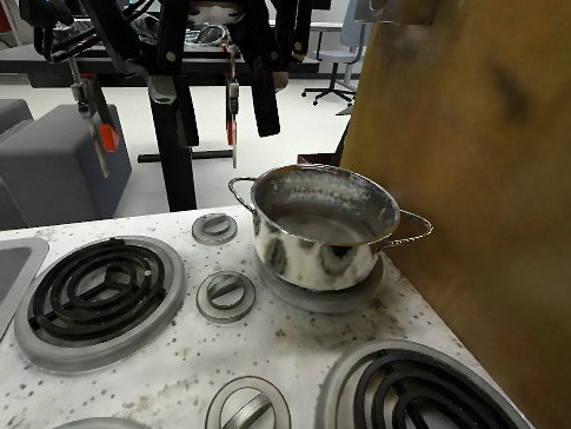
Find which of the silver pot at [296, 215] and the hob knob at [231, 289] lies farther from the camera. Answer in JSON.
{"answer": "silver pot"}
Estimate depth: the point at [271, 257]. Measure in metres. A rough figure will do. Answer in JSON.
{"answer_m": 0.23}
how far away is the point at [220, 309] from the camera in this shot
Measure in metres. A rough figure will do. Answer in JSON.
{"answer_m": 0.23}
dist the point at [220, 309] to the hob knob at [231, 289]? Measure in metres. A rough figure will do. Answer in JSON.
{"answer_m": 0.02}
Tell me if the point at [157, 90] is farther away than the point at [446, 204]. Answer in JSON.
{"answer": false}
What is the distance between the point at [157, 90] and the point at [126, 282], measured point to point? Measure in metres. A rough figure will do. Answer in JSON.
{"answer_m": 0.18}
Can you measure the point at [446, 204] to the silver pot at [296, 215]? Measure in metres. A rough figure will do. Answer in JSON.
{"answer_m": 0.15}
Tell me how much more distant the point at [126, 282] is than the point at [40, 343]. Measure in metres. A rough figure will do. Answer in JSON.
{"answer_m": 0.06}
